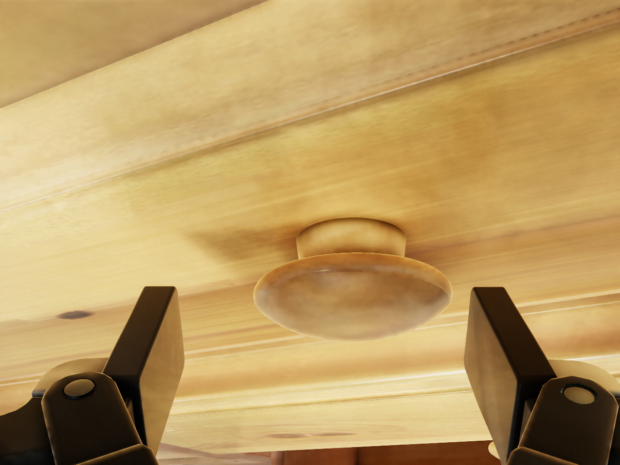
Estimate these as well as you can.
How far back from the lens is pixel (461, 411)?
=> approximately 318 mm
distance from pixel (56, 134) to pixel (266, 247)?
=> approximately 59 mm
Work out how far pixel (266, 247) is from the camera's viewpoint.
=> approximately 166 mm
Find which of pixel (434, 15) and pixel (56, 134) lies farther from the camera.
=> pixel (56, 134)
how much further back is pixel (394, 403) compared to pixel (462, 298)
=> approximately 103 mm
Along the viewing direction, how far away is pixel (351, 282)?
=> approximately 136 mm
What's the distance between pixel (461, 411) and pixel (394, 403)?
=> approximately 38 mm
